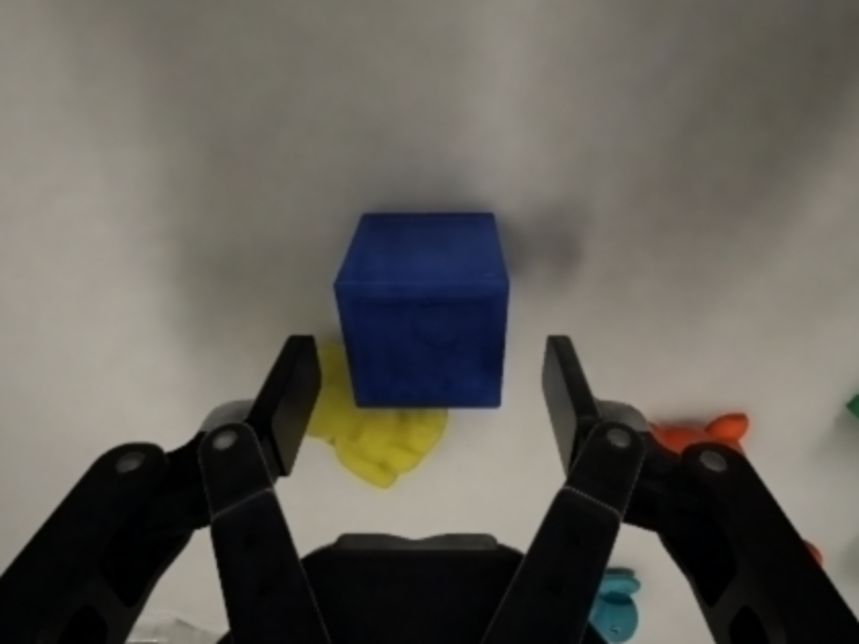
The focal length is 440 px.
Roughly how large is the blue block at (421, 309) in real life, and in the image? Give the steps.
Real size ≈ 7.4 cm
Edges: (421, 213), (421, 408)
Apparent size = 408 - 213 = 195 px
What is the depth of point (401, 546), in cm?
8.2
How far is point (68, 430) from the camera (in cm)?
24.6
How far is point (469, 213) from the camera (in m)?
0.173
